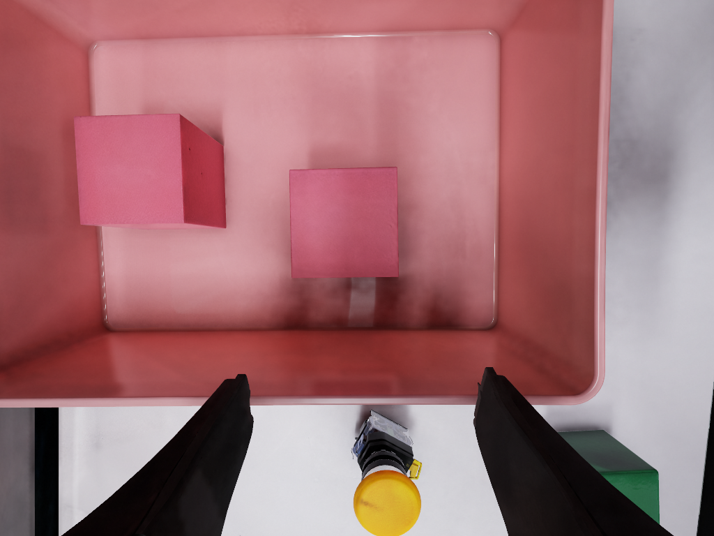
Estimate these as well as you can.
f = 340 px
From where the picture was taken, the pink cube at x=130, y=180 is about 0.187 meters away.
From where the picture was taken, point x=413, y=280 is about 0.246 meters away.
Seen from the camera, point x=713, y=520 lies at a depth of 0.267 meters.
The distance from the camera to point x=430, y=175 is 0.241 meters.
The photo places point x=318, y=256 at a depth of 0.187 meters.
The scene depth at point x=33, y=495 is 0.261 meters.
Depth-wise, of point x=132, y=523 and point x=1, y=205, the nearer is point x=132, y=523.
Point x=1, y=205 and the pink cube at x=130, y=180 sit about 0.073 meters from each other.
